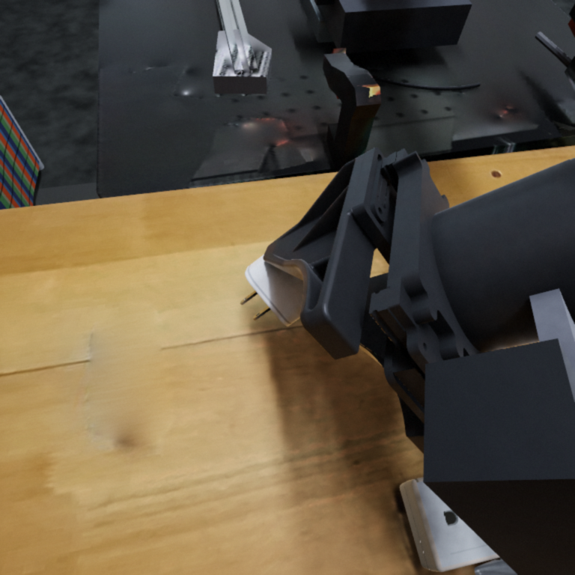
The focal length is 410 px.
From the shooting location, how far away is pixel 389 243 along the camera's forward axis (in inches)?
6.29

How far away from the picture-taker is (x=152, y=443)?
242mm

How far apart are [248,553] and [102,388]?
0.129 metres

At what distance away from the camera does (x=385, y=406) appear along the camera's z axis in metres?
0.258

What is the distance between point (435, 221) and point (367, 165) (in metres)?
0.041

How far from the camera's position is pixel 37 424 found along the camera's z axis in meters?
0.245

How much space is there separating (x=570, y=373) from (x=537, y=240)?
0.203 ft

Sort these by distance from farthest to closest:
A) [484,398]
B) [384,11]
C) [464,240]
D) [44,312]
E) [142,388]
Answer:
[384,11] → [44,312] → [142,388] → [464,240] → [484,398]

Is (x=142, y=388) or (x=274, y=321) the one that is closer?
(x=142, y=388)

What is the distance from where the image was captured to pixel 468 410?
7.5cm

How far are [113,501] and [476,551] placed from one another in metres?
0.188

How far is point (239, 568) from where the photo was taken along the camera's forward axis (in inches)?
8.35

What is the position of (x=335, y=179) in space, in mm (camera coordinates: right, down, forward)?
(23, -52, 197)

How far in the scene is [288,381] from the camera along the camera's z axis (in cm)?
26.4

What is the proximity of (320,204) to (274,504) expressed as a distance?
0.165 m

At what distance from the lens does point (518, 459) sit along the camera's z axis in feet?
0.212

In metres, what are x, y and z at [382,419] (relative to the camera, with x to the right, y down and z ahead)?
(0.059, 0.082, 0.254)

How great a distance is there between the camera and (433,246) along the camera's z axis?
14.3 cm

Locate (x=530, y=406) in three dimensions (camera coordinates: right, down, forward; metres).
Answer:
(0.041, 0.020, 0.069)

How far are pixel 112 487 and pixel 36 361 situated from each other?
0.097 m

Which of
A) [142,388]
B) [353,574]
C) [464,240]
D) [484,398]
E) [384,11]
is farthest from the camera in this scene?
[384,11]

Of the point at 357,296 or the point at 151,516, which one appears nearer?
the point at 357,296

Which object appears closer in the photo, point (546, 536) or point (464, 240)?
point (546, 536)
